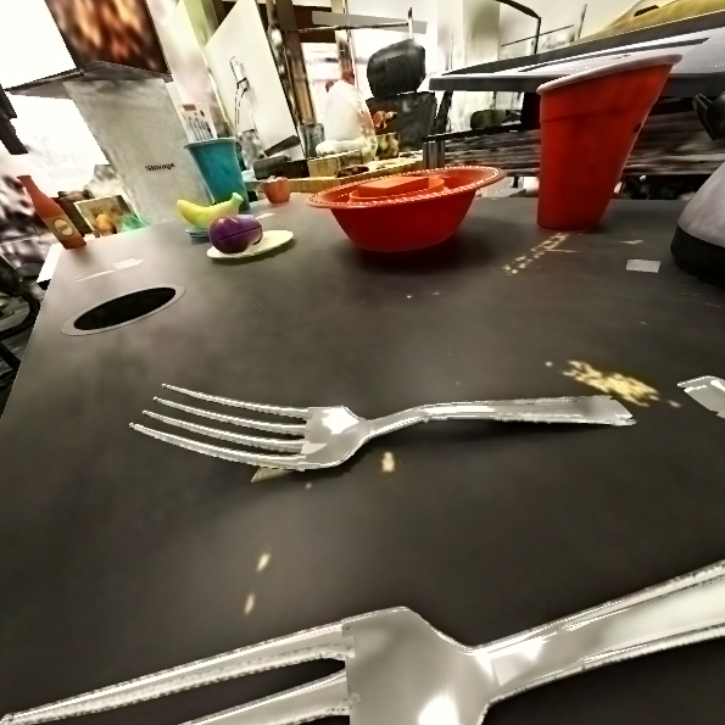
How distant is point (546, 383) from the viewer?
0.103m

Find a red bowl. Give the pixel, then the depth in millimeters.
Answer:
(388,228), 217 millimeters

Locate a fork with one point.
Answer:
(397,685)

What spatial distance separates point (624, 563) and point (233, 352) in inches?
6.58

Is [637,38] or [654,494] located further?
[637,38]

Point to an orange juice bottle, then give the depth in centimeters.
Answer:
(65,235), 49.9 centimeters

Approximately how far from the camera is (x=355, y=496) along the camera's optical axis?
0.269 ft

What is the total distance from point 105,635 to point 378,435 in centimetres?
7.9

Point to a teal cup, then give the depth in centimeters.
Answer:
(215, 169), 54.1 centimeters

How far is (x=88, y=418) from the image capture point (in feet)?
0.427

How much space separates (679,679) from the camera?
4.7cm

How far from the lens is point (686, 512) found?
0.065 metres

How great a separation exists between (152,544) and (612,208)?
404 millimetres

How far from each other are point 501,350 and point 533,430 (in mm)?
44

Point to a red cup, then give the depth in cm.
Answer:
[589, 163], 19.2 cm

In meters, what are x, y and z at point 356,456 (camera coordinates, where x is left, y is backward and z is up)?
(0.001, -0.092, -0.030)

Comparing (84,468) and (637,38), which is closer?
(84,468)

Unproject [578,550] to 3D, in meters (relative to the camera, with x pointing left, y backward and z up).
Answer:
(-0.051, -0.063, -0.043)

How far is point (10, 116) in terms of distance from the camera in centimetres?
44.7

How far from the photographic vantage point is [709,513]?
64 mm

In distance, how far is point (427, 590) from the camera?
0.063 metres

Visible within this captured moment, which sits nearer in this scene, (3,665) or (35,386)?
(3,665)
